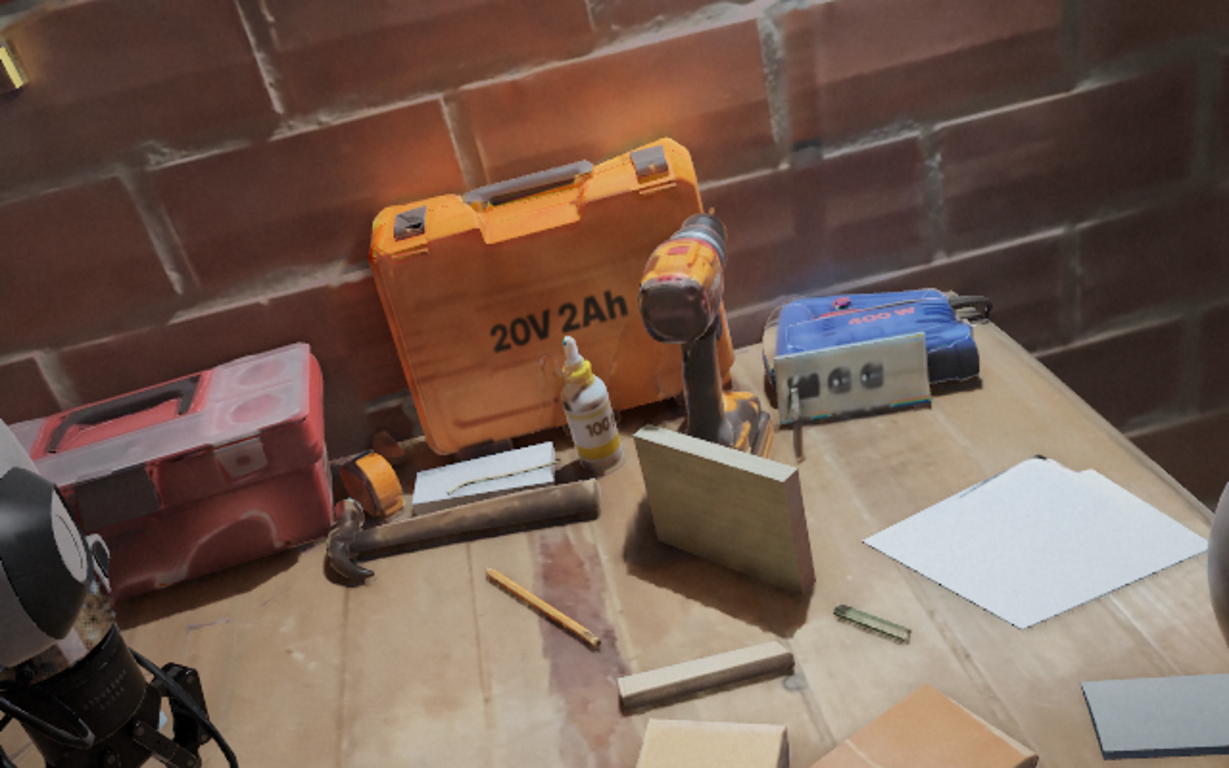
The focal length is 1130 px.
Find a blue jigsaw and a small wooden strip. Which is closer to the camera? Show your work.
Blue jigsaw: pixel (828, 377), depth: about 106.9 cm
Small wooden strip: pixel (688, 680), depth: about 81.1 cm
Comparison: 81.1 < 106.9
Closer to the camera: small wooden strip
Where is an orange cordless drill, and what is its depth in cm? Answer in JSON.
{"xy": [686, 269], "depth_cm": 90.3}
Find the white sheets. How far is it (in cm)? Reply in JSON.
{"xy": [1064, 523], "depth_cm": 88.5}
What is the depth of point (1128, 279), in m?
1.291
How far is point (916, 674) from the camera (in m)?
0.788
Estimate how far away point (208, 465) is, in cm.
100.6
